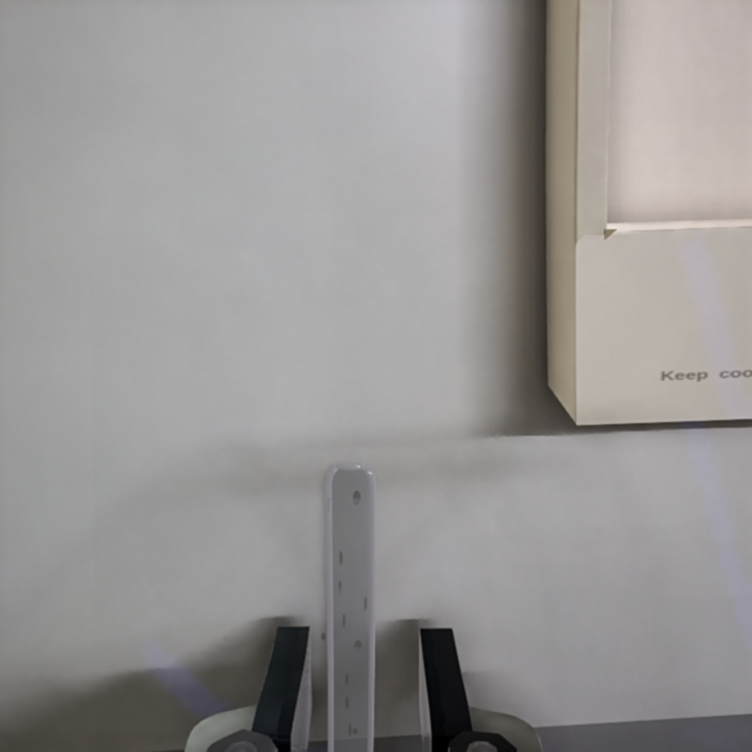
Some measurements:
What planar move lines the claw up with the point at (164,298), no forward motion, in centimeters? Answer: 4 cm left and 8 cm up, then it's aligned.
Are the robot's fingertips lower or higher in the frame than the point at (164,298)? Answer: In the frame, the robot's fingertips appear lower than the point at (164,298).
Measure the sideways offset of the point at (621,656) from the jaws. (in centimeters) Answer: About 6 cm right.
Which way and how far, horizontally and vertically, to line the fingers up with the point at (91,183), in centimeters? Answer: 6 cm left and 10 cm up in the tool frame.
